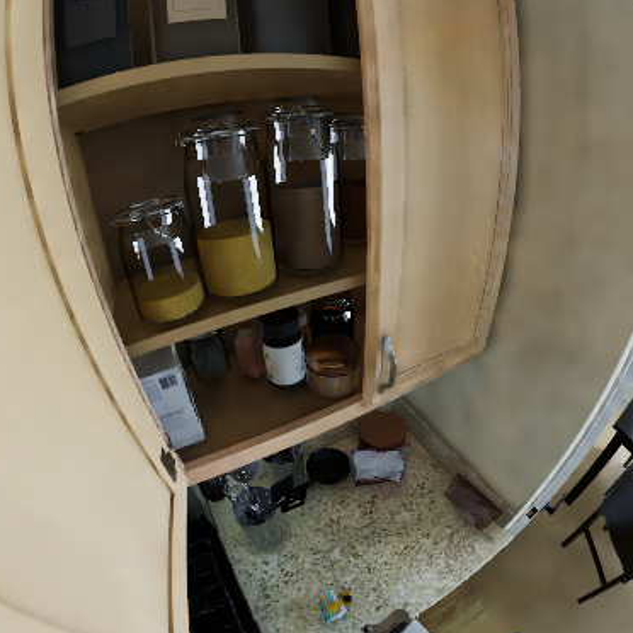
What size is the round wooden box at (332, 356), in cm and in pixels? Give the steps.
True size ≈ 12.7 cm
Opposite edges: (332, 333), (332, 396)
Apparent size = 396 - 333 = 63 px
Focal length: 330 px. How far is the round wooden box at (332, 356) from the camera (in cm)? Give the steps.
Depth = focal length · true size / apparent size = 330 · 12.7 / 63 = 66.5 cm
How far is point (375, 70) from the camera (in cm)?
29.0
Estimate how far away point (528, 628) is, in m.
1.035
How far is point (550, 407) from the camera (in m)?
0.598
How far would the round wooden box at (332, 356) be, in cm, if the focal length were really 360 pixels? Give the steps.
Depth = focal length · true size / apparent size = 360 · 12.7 / 63 = 72.6 cm
